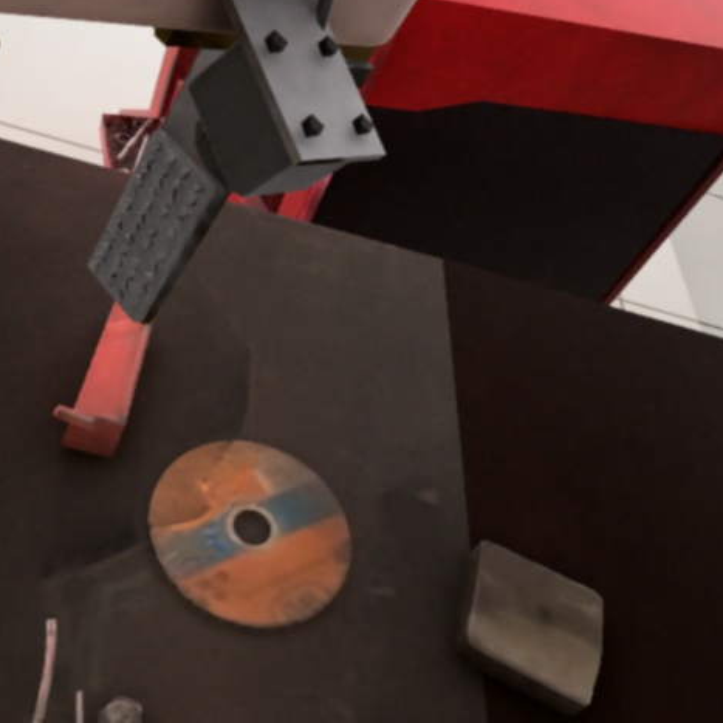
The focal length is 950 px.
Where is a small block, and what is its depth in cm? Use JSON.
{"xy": [511, 620], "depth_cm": 40.7}
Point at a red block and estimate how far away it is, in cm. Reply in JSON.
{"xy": [95, 401], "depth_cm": 40.4}
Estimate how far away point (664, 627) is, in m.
0.448
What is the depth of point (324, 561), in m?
0.413
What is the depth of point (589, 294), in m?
1.031
